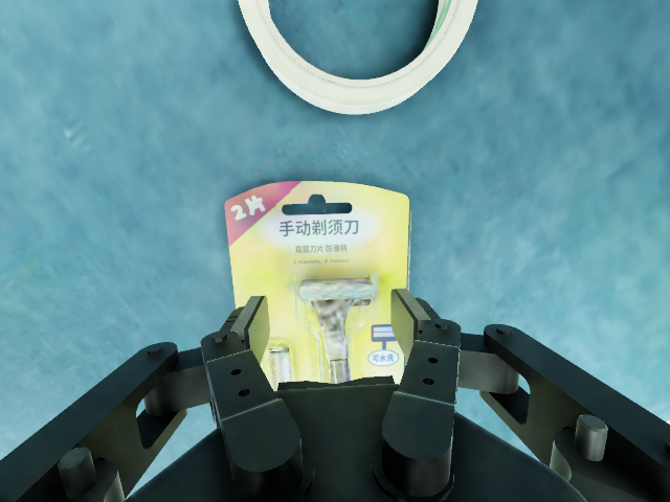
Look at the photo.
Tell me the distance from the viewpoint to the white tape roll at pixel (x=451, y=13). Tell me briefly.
The white tape roll at pixel (x=451, y=13) lies at roughly 0.128 m from the camera.
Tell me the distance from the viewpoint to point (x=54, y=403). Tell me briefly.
Point (x=54, y=403) lies at roughly 0.189 m from the camera.
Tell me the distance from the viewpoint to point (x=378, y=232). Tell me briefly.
Point (x=378, y=232) lies at roughly 0.164 m from the camera.
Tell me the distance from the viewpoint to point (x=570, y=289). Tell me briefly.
Point (x=570, y=289) lies at roughly 0.181 m from the camera.
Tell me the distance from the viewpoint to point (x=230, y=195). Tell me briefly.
Point (x=230, y=195) lies at roughly 0.162 m from the camera.
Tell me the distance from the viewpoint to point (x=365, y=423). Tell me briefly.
Point (x=365, y=423) lies at roughly 0.069 m from the camera.
